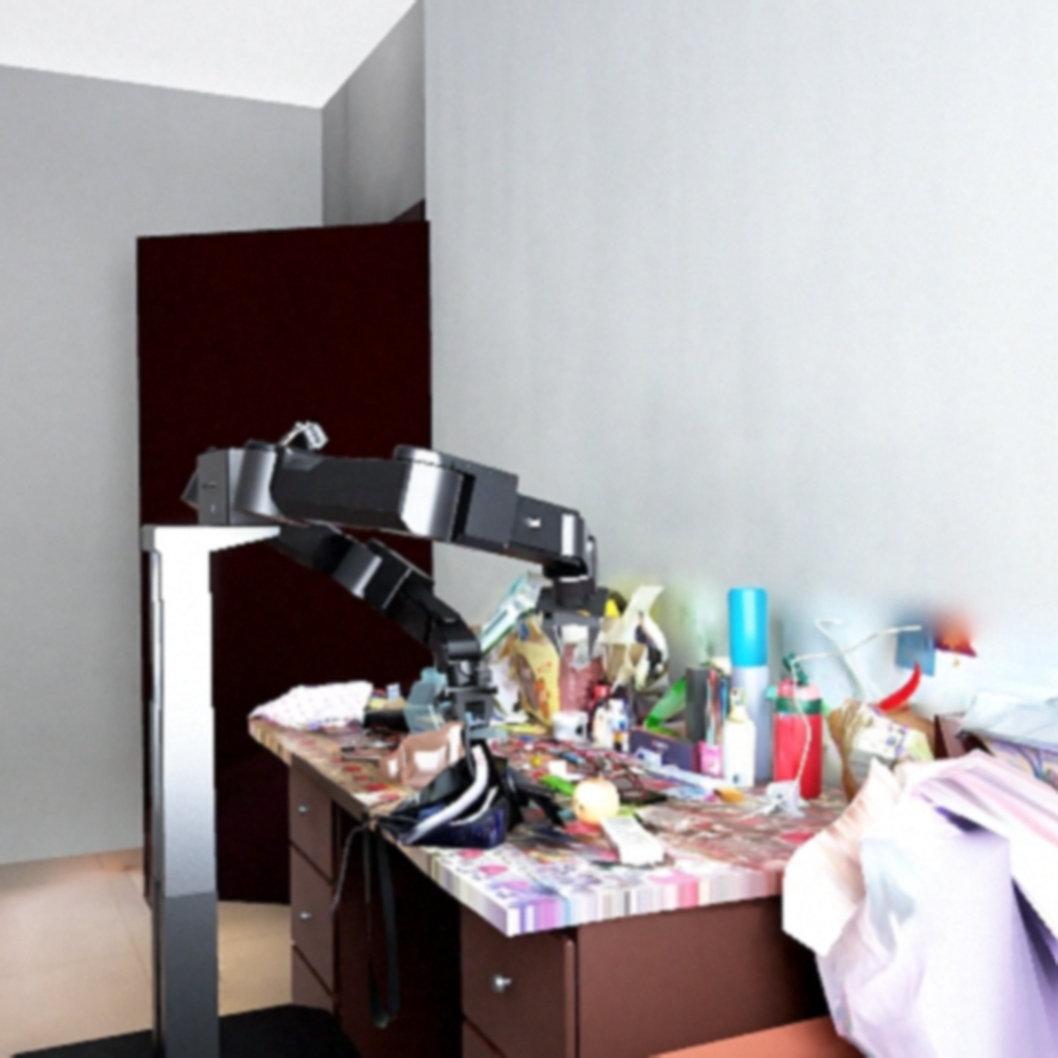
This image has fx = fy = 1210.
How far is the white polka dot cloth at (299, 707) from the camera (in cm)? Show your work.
Actual span ≈ 23.1 cm
Edges: (253, 711), (367, 702)
Span in pixels = √((367 − 253)² + (711 − 702)²) = 114 px
Depth = focal length × actual span ÷ span in pixels = 1210 × 23.1 ÷ 114 = 245.2 cm
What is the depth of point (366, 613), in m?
3.574
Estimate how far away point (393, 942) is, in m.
1.646
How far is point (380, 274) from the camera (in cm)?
354.5
